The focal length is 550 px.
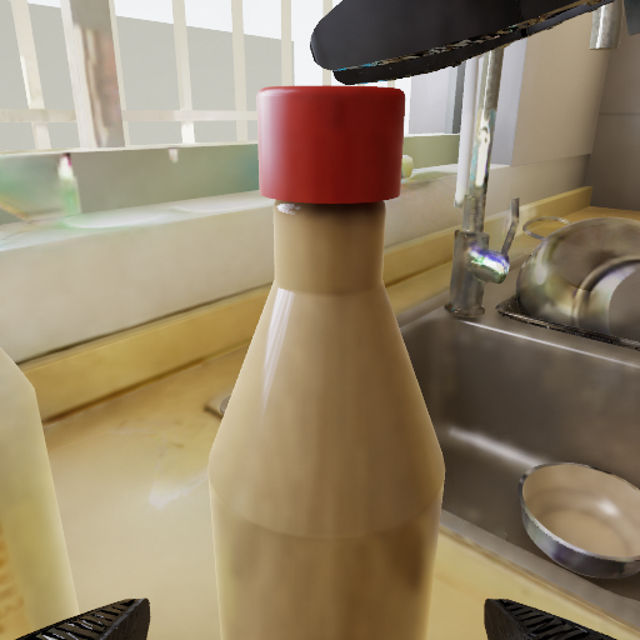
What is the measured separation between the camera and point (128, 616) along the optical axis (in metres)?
0.139

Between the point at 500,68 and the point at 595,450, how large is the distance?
17.10 inches

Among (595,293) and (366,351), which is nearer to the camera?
(366,351)

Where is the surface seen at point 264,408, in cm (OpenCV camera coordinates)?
(-1.3, 2.0, 12.5)

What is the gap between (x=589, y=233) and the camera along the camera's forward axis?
72.3 cm

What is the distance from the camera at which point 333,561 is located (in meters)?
0.123

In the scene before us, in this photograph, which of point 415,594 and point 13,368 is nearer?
point 415,594

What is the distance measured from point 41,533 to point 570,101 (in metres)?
1.370

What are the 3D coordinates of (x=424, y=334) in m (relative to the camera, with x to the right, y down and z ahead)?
(0.131, 0.018, 0.686)

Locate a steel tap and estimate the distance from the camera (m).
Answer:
[470, 250], 0.650 m

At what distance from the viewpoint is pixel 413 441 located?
12.9cm

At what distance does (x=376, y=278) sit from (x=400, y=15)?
66 mm

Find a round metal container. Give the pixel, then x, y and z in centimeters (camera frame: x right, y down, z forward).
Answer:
(600, 516), at (30.2, 21.2, 59.0)

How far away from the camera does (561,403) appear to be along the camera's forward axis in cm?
63.1

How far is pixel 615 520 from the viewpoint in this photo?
0.578 metres

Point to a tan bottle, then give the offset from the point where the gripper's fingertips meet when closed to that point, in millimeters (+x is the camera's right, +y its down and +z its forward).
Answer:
[288, 554], offset (-6, -29, -50)

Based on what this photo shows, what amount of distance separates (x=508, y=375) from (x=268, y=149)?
0.612 meters

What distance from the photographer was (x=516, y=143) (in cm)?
106.9

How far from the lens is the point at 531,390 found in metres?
0.651

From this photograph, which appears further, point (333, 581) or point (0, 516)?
point (0, 516)
